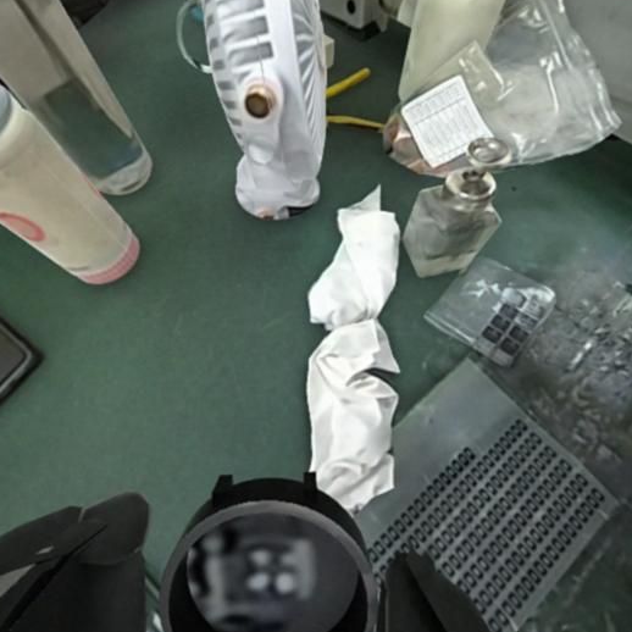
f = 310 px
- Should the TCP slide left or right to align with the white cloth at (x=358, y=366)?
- Right.
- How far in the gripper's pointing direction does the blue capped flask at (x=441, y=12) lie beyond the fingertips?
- 23.7 cm.
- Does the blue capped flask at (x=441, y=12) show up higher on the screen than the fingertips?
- Yes.
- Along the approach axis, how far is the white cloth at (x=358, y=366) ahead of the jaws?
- 17.3 cm.
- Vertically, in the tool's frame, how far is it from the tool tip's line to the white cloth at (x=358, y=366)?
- 1.4 cm up.
